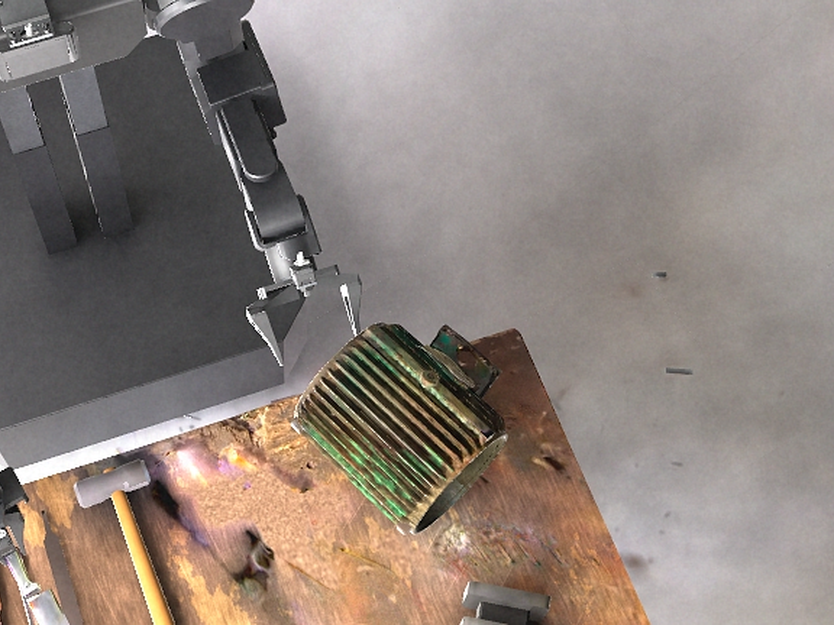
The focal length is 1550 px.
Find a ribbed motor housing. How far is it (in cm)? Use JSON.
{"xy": [420, 469], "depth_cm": 183.8}
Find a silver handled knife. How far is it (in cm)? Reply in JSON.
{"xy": [47, 604], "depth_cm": 187.8}
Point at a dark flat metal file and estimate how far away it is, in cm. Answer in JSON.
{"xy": [61, 579], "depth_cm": 195.5}
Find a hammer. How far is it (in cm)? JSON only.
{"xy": [154, 593], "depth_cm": 192.3}
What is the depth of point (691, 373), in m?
2.69
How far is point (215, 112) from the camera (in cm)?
206.4
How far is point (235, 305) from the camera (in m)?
2.49
